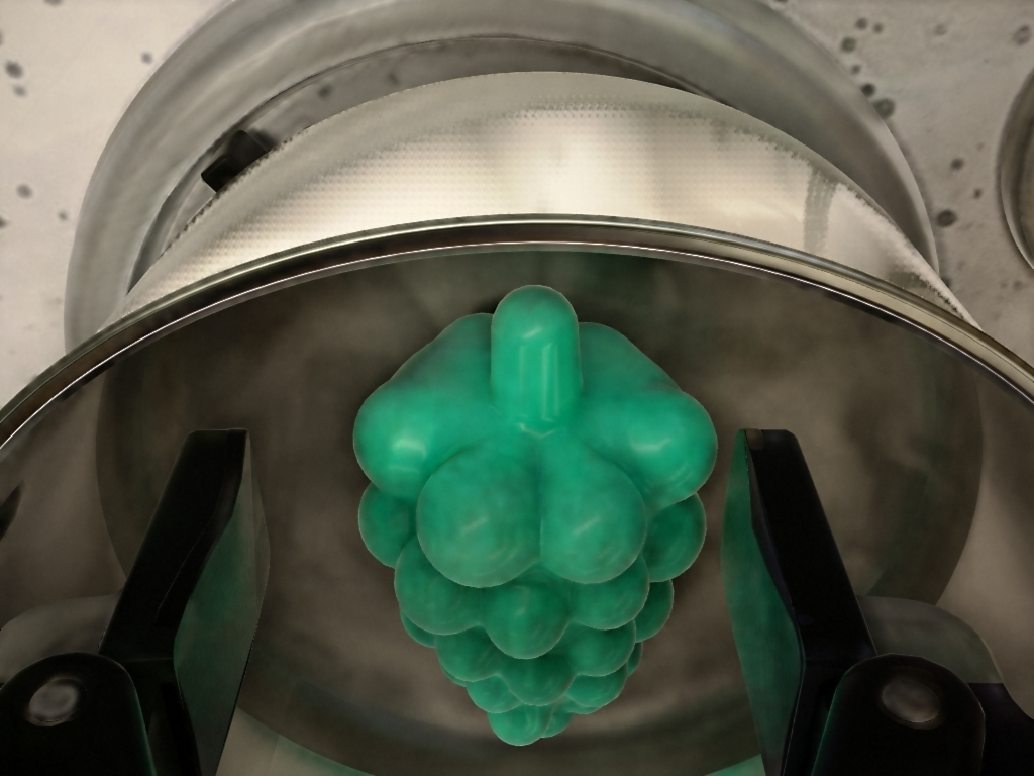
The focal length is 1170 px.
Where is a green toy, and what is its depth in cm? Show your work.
Location: (558, 526)
Opposite edges: (403, 624), (676, 384)
Size in pixels = √((676 - 403)² + (624 - 384)²) = 363 px
True size ≈ 4.4 cm
Depth = focal length · true size / size in pixels = 1170 · 4.4 / 363 = 14.2 cm
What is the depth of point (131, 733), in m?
0.093
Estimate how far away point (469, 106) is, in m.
0.122
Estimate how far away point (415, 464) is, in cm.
13.8
